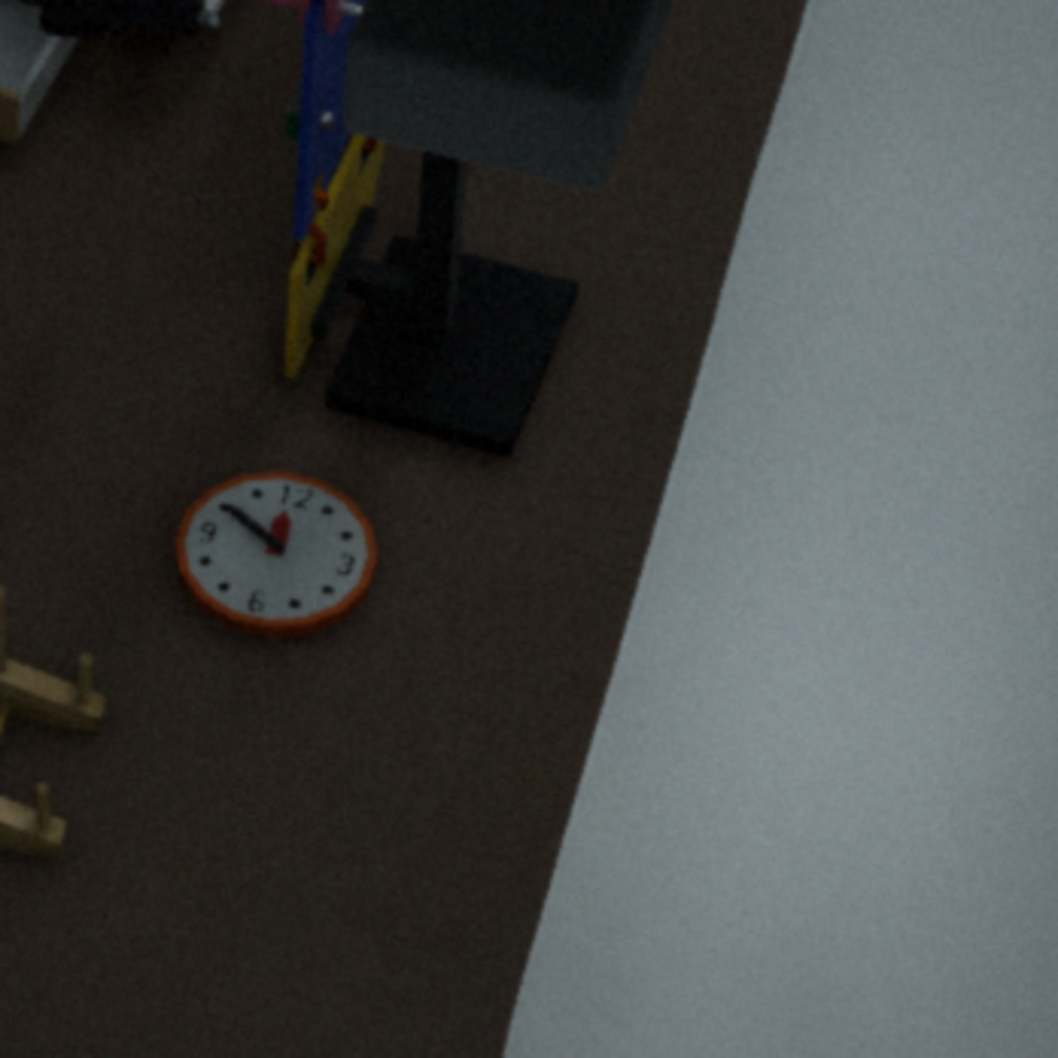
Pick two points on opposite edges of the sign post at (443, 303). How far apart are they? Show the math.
Physical size ≈ 15.6 cm
Endpoints: (337, 260), (556, 350)
Size in pixels = sqrt((556 - 337)^2 + (350 - 260)^2) = 237 px
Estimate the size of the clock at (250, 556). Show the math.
Physical size ≈ 12.8 cm
Endpoints: (176, 564), (373, 544)
Size in pixels = sqrt((373 - 176)^2 + (564 - 544)^2) = 198 px
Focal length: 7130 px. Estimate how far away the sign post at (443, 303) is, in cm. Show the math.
Distance from the camera = focal length * physical size / size in pixels = 7130 * 15.6 / 237 = 469.3 cm
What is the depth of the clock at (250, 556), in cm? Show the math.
Distance from the camera = focal length * physical size / size in pixels = 7130 * 12.8 / 198 = 460.9 cm
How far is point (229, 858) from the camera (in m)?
4.447
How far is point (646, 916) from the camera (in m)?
4.422
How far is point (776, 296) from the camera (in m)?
4.753
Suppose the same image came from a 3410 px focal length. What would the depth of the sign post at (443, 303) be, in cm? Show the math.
Distance from the camera = focal length * physical size / size in pixels = 3410 * 15.6 / 237 = 224.5 cm
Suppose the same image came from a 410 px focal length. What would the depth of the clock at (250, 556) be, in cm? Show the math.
Distance from the camera = focal length * physical size / size in pixels = 410 * 12.8 / 198 = 26.5 cm
